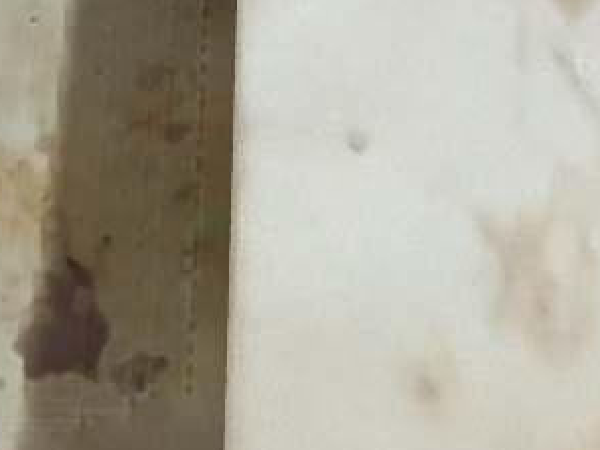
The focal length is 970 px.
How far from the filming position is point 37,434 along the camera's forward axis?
0.493 meters

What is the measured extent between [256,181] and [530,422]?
0.079 m

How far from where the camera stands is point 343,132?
0.750ft

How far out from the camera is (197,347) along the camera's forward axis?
51.2 cm

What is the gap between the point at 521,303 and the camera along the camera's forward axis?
21.2cm

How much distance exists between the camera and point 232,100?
1.869 feet

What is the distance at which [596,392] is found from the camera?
20.5cm

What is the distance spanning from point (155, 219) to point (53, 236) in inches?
2.24

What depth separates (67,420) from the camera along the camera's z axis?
0.496 m

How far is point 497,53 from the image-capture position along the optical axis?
9.39 inches

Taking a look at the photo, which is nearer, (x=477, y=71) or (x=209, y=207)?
(x=477, y=71)

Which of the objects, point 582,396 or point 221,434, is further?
point 221,434

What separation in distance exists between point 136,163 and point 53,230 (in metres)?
0.060

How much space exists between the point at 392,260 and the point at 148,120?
0.372m

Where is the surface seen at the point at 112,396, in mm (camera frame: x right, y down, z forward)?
(-97, 89, 501)

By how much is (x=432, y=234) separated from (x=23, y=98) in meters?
0.409

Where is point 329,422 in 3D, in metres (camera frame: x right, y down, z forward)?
(0.006, 0.041, 0.200)

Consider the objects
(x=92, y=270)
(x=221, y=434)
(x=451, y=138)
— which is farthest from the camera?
(x=92, y=270)

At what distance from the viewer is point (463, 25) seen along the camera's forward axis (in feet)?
0.793

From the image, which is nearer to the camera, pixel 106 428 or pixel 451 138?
pixel 451 138

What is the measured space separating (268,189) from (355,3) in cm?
5.6

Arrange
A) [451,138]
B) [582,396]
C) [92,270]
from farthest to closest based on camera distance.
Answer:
[92,270] → [451,138] → [582,396]

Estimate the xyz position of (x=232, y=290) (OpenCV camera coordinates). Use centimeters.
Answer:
(-1.5, 1.4, 21.1)
